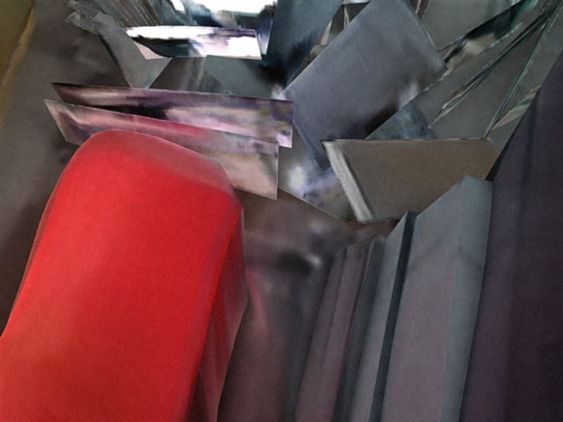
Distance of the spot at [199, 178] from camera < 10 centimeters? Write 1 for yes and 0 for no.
0

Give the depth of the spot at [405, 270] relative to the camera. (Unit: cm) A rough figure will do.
15 centimeters.

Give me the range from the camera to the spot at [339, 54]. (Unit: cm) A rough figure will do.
Looks like 22 centimeters.

